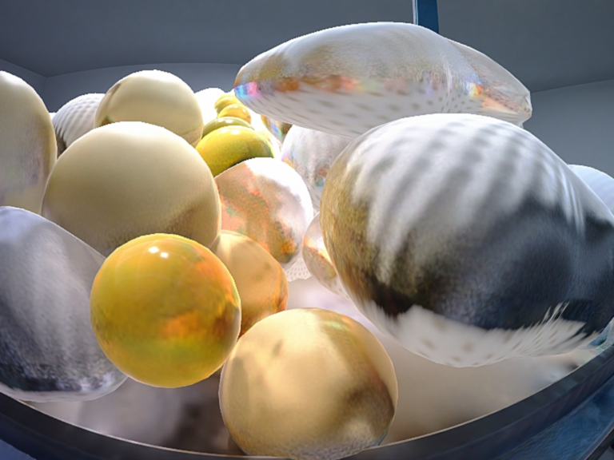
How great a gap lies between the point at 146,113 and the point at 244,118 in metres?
0.232

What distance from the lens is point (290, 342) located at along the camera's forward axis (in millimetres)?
85

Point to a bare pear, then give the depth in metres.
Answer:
(289, 388), 0.073 metres

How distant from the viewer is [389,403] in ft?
0.261

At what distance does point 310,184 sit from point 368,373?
0.379ft

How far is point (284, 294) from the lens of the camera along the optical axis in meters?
0.133

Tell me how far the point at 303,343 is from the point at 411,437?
83 millimetres

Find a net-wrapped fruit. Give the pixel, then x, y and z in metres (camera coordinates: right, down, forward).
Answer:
[446,239], at (0.027, 0.002, 0.049)

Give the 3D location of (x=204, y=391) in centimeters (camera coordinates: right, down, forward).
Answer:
(-5.3, 8.4, 12.2)

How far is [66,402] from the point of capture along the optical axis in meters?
0.083

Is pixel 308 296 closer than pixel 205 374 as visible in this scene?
No

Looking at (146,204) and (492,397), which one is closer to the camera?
(146,204)

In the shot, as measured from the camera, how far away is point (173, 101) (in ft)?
0.479

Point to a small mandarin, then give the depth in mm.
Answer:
(162, 312), 56 mm

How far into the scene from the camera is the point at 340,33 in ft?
0.264

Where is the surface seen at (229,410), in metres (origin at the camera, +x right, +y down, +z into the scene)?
(-0.026, 0.060, 0.078)

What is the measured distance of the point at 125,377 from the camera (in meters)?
0.067

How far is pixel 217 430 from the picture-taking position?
0.327 feet

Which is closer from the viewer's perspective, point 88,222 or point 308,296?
point 88,222

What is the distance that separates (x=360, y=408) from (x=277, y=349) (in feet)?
0.104
